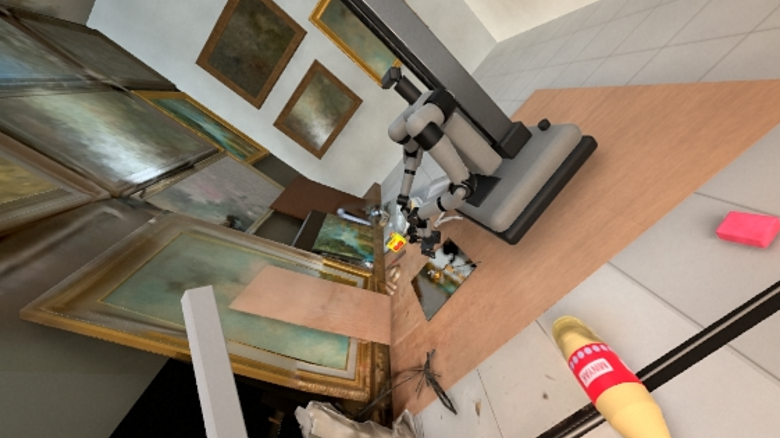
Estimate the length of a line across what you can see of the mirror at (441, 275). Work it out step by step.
Physical size ≈ 34.0 cm
Edges: (419, 301), (462, 251)
Apparent size = √((462 - 419)² + (301 - 251)²) = 66 px
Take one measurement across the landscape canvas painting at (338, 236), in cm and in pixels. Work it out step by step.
Physical size ≈ 43.8 cm
Edges: (319, 231), (373, 247)
Apparent size = √((373 - 319)² + (247 - 231)²) = 56 px
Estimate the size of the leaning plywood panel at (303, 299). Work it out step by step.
Physical size ≈ 75.7 cm
Edges: (247, 286), (390, 320)
Apparent size = √((390 - 247)² + (320 - 286)²) = 147 px
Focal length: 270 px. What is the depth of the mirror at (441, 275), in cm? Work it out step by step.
Distance = focal length · physical size / apparent size = 270 · 34.0 / 66 = 139.1 cm
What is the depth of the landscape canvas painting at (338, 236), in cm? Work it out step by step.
Distance = focal length · physical size / apparent size = 270 · 43.8 / 56 = 211.2 cm
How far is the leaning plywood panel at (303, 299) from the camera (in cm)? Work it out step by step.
Distance = focal length · physical size / apparent size = 270 · 75.7 / 147 = 139.0 cm
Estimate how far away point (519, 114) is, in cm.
167.9
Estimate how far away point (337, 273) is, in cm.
168.9
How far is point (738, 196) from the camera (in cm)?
62.3
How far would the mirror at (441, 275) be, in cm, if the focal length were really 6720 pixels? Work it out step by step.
Distance = focal length · physical size / apparent size = 6720 · 34.0 / 66 = 3461.8 cm
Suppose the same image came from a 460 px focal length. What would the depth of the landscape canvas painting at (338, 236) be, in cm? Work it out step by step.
Distance = focal length · physical size / apparent size = 460 · 43.8 / 56 = 359.8 cm
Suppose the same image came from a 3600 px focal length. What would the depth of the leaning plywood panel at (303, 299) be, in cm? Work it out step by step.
Distance = focal length · physical size / apparent size = 3600 · 75.7 / 147 = 1853.9 cm
